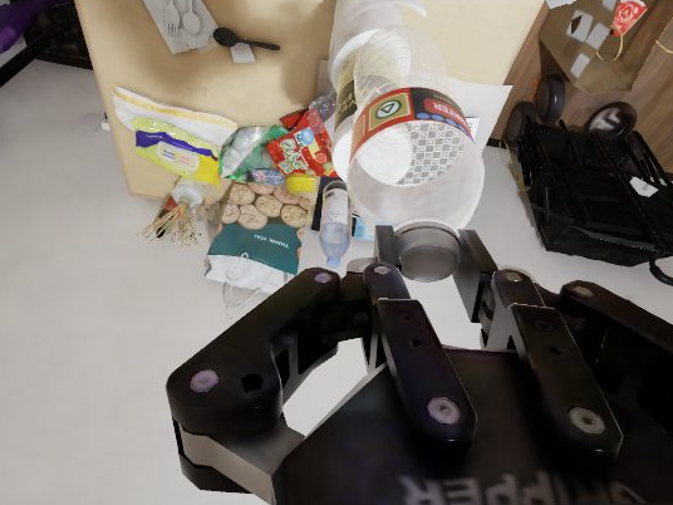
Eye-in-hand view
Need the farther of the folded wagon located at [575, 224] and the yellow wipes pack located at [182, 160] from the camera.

The folded wagon

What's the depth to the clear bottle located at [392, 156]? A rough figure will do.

17 centimeters

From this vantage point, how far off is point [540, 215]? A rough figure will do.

129 centimeters

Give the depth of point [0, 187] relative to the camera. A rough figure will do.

108 centimeters

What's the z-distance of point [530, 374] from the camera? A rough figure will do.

8 centimeters

